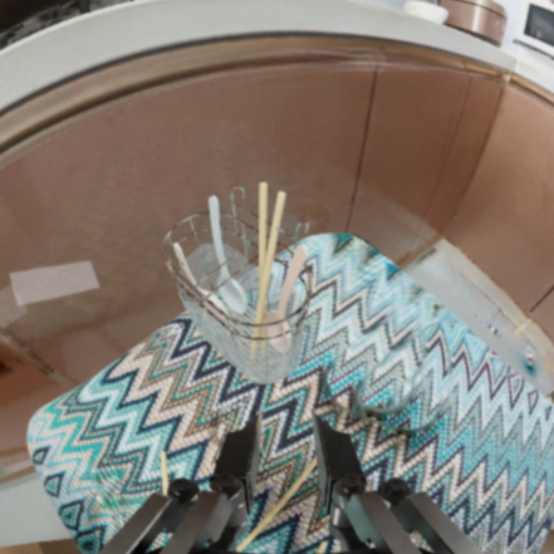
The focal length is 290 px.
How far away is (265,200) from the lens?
0.741 feet

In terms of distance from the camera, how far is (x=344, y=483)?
6.6 cm

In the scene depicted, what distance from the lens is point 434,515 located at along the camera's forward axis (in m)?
0.044

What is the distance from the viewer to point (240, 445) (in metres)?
0.093

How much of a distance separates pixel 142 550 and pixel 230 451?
0.173 ft

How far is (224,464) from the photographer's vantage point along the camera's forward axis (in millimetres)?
82

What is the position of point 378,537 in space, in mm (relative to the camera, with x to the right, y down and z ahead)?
(22, 58, 42)

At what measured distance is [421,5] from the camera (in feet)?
1.694

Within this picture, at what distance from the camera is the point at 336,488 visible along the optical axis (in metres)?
0.068

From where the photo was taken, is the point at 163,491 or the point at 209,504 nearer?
the point at 209,504

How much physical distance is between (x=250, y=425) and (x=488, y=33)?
1.365m

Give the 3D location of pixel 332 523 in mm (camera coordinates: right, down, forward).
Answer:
(17, 80, 67)

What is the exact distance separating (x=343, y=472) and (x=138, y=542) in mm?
64

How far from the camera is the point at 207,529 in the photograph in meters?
0.048

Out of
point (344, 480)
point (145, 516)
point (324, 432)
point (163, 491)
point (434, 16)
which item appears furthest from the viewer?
point (434, 16)

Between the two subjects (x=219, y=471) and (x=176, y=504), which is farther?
(x=219, y=471)

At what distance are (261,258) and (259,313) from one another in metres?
0.057
